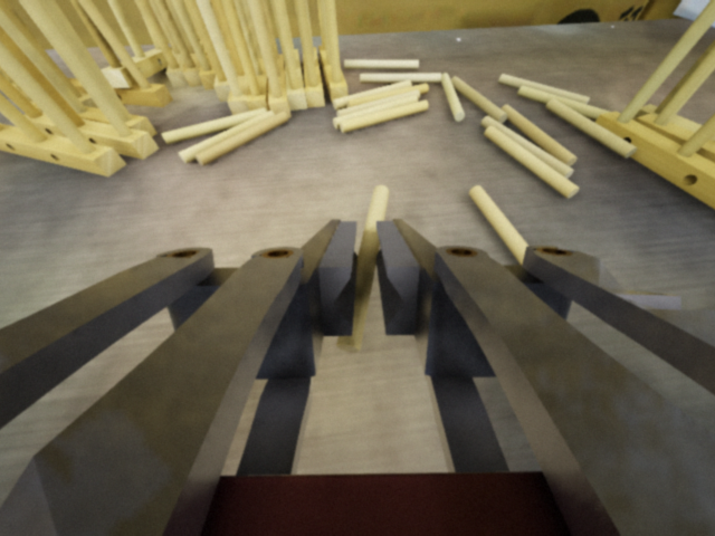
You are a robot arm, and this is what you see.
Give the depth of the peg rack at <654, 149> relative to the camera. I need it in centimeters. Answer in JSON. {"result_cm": 18.9}
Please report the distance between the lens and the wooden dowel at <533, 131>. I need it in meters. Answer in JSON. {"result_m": 0.219}
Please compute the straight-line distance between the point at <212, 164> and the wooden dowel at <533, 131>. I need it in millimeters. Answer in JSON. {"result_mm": 275}
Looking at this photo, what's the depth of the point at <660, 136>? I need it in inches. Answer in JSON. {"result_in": 7.6}
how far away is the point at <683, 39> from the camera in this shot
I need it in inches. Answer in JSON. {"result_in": 6.4}
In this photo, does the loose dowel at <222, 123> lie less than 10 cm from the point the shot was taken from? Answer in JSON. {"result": false}
